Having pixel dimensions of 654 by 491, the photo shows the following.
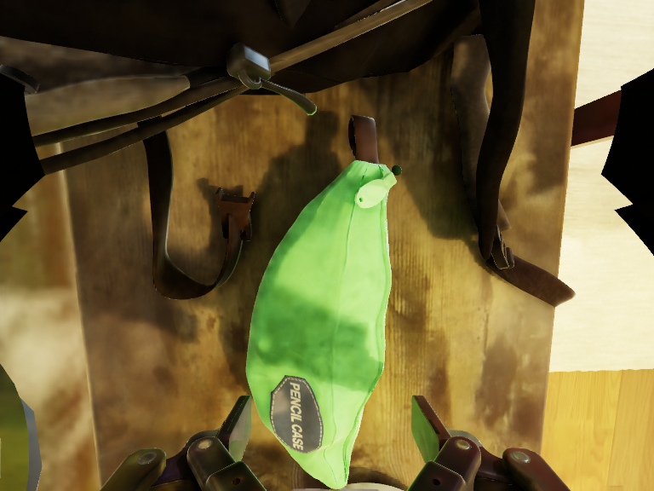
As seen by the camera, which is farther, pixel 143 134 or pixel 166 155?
pixel 166 155

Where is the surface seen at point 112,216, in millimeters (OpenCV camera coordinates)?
(-151, -20, 200)

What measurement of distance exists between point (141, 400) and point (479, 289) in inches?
10.53

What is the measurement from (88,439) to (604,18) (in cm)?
150.6

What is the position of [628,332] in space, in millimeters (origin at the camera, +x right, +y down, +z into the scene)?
(1069, 306, 1007)

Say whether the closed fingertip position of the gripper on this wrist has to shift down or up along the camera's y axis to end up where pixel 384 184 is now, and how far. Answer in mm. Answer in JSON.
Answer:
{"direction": "up", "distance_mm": 122}

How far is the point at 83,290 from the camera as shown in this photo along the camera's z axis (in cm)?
20.6

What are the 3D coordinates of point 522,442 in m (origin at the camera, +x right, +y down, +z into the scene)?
(0.155, 0.156, 0.225)

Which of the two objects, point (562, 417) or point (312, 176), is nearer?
point (312, 176)

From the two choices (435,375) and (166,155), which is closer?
(166,155)

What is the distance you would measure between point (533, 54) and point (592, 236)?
1.089 meters

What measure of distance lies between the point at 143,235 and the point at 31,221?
0.077 m

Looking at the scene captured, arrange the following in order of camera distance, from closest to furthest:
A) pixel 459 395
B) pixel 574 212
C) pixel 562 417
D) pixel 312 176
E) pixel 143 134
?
pixel 143 134 → pixel 312 176 → pixel 459 395 → pixel 574 212 → pixel 562 417

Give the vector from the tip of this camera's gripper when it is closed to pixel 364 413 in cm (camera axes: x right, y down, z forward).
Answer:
(2.7, 3.9, 5.3)

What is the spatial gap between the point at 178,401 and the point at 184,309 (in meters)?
0.073

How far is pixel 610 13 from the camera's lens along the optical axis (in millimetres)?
874

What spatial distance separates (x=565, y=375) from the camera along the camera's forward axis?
3.412 ft

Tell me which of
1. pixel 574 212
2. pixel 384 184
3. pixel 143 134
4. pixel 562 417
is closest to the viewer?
pixel 143 134

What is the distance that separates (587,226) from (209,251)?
1.224m

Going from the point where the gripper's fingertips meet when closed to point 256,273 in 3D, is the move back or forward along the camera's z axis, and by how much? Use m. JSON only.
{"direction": "forward", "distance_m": 0.039}

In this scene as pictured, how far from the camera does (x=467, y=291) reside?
8.24 inches

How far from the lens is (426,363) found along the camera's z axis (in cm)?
21.6

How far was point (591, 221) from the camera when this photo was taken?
956mm

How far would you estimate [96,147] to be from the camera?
0.293 ft

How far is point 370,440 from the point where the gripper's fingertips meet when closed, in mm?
89

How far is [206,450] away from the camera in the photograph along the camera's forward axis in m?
0.106

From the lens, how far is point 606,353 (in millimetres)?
1017
